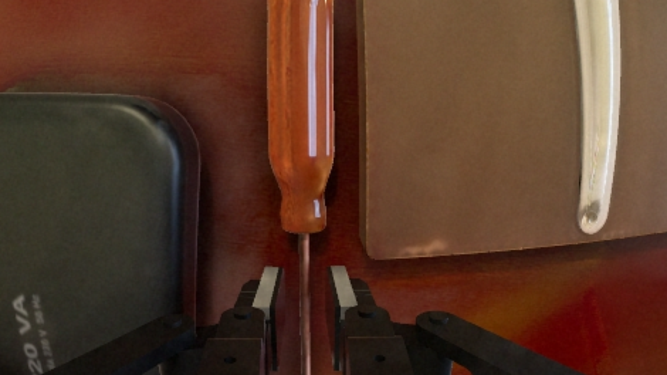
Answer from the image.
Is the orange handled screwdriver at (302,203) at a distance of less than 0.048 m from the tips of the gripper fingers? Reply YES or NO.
YES
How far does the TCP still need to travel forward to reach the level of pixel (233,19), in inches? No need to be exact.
1 in
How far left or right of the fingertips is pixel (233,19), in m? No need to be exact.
left 0.03 m
